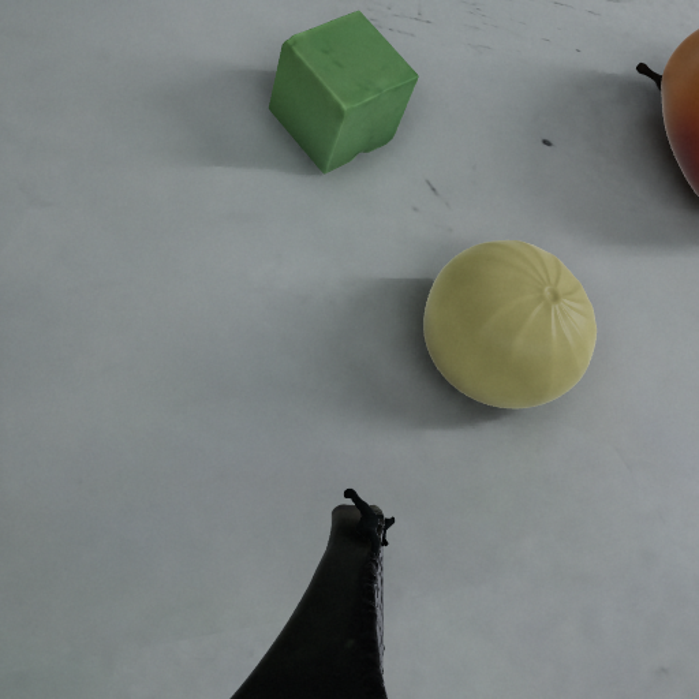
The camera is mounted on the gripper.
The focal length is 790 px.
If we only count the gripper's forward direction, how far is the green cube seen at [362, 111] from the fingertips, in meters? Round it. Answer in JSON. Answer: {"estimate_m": 0.18}
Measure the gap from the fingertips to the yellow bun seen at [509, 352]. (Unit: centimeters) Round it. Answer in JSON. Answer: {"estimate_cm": 12}
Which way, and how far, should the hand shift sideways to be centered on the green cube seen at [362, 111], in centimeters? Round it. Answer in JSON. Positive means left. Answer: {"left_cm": 3}
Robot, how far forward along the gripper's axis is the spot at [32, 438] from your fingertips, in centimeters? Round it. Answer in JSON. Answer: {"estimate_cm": 10}
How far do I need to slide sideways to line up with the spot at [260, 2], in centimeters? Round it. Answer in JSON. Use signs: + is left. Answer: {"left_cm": 7}
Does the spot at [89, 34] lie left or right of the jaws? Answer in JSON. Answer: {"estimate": "left"}
